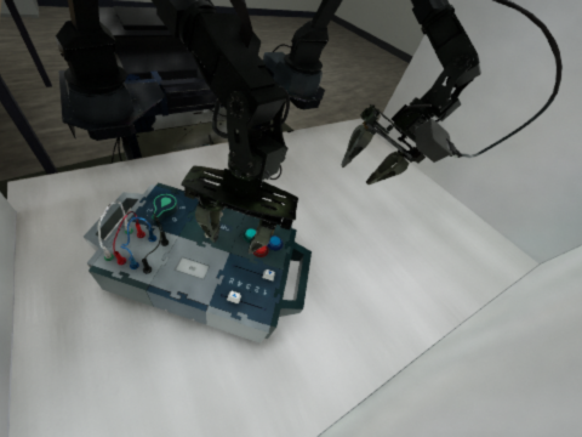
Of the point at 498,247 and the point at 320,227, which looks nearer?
the point at 320,227

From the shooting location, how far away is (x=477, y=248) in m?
0.77

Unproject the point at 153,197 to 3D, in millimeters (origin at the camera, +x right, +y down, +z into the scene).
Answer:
(-283, -44, 474)

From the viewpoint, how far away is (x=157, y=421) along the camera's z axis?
0.34 m

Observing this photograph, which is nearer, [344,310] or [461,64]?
[461,64]

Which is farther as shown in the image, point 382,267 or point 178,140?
point 178,140

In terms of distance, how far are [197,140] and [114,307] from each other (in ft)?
2.31

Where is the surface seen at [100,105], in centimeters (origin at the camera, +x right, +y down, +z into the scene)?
(-41.9, -24.9, 49.2)

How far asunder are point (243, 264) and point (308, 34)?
2.171 ft

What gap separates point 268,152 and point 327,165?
616 mm

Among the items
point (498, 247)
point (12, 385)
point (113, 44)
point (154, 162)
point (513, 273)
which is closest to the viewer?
point (12, 385)

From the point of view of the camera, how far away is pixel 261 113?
0.774 ft

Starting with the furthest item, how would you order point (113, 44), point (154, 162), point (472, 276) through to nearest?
point (472, 276)
point (154, 162)
point (113, 44)

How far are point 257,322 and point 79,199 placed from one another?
503 millimetres

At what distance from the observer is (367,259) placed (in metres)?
0.64

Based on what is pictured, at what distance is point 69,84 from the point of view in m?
0.48

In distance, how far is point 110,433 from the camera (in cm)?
31.7

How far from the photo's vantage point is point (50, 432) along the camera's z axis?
11.71 inches

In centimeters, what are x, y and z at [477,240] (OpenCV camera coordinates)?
(50.8, 6.2, 78.9)

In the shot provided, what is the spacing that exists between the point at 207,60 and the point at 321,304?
466 mm

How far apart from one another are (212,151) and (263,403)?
641 mm

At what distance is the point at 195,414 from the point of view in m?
0.36

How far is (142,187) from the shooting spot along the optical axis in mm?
588
